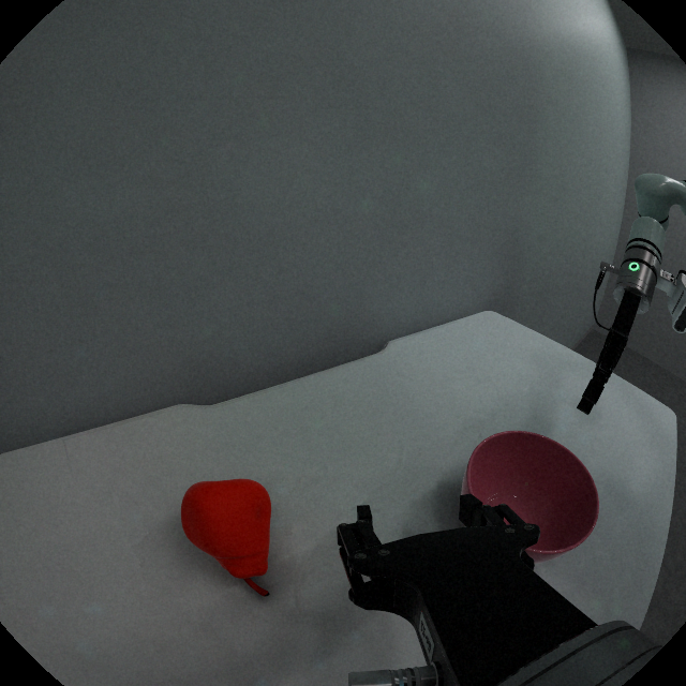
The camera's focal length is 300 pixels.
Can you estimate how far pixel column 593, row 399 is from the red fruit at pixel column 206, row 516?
approx. 36.1 cm
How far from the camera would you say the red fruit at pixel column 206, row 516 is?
approx. 17.9 cm
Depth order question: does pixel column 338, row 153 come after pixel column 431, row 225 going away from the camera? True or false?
false
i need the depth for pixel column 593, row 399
approx. 23.1 cm
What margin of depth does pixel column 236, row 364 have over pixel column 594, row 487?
approx. 22.9 cm
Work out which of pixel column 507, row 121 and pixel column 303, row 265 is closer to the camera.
pixel column 303, row 265
